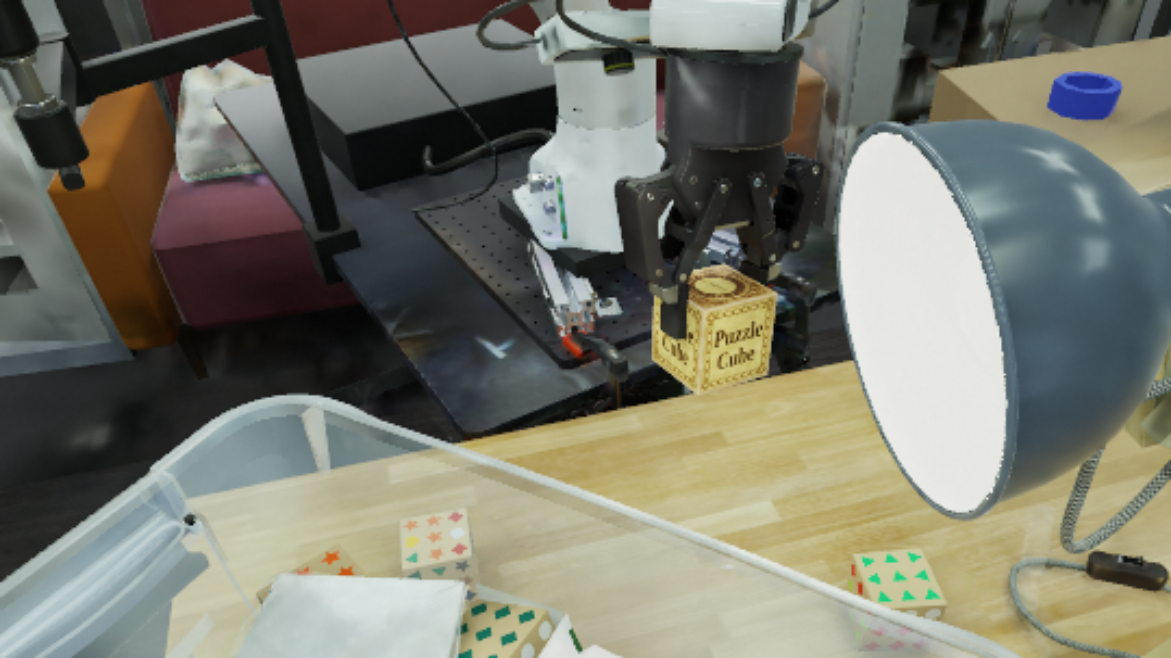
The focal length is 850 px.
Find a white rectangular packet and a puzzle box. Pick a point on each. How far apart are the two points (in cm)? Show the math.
White rectangular packet: at (413, 617), depth ≈ 47.7 cm
Puzzle box: at (735, 302), depth ≈ 53.5 cm
Gap across the image ≈ 26.4 cm
Depth gap = 53.5 - 47.7 = 5.8 cm
Straight-line distance = √(gap across the image² + depth gap²) = √(26.4² + 5.8²) = 27.0 cm
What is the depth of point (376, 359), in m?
2.255
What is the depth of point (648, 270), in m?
0.507
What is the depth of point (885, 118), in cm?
228.4
